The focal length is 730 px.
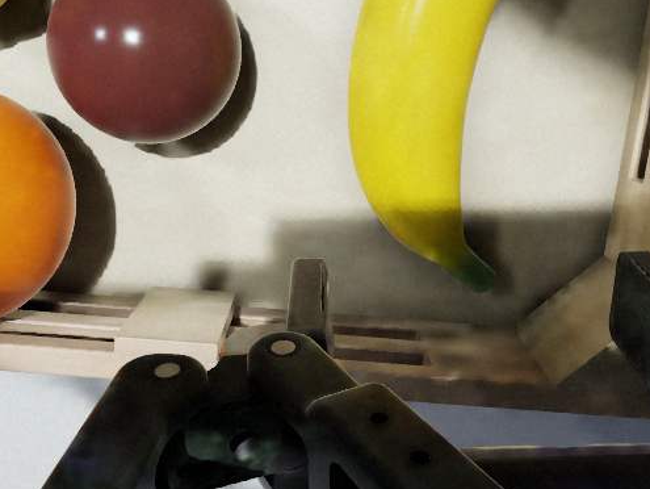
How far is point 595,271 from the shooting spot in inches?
9.90

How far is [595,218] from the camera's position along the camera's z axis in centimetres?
25.3

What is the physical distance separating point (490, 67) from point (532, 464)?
6.73 inches

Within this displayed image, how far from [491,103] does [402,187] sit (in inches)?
1.90

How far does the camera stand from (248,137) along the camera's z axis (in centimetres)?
24.6

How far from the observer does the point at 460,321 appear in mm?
262

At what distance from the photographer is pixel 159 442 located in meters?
0.102

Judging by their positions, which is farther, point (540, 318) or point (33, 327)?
point (540, 318)

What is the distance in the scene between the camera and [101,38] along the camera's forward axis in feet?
0.620

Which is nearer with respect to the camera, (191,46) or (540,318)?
(191,46)

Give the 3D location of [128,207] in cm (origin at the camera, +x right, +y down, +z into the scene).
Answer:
(-6.8, -1.3, 25.2)

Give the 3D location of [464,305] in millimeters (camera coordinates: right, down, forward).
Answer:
(50, 22, 261)

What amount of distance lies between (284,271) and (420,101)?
0.081 metres

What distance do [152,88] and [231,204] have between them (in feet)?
0.213

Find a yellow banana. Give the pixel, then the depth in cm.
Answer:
(395, 153), 21.7 cm

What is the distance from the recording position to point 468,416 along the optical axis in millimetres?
279

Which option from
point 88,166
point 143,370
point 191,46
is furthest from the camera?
point 88,166

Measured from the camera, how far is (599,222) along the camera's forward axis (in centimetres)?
25.3
